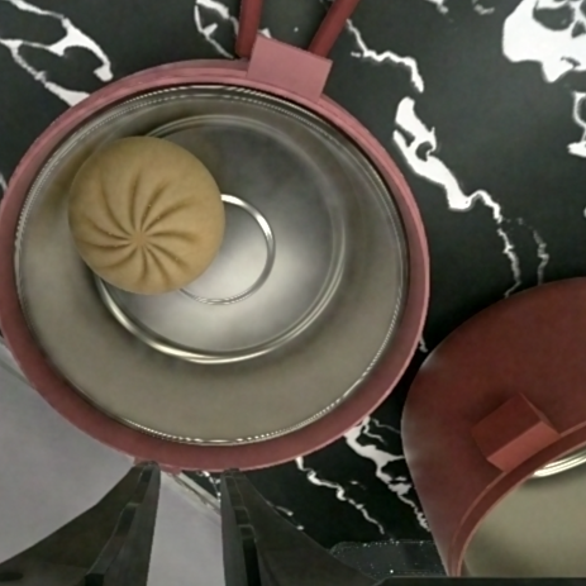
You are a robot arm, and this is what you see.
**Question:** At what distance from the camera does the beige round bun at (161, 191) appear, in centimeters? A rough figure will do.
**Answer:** 17 cm

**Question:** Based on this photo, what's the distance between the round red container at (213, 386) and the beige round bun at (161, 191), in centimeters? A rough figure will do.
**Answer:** 10 cm

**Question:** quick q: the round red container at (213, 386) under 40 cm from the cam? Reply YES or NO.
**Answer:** YES

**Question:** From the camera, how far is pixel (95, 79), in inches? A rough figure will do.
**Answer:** 7 in

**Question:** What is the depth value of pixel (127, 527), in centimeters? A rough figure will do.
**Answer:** 8 cm

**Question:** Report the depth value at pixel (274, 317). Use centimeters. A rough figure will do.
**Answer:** 23 cm

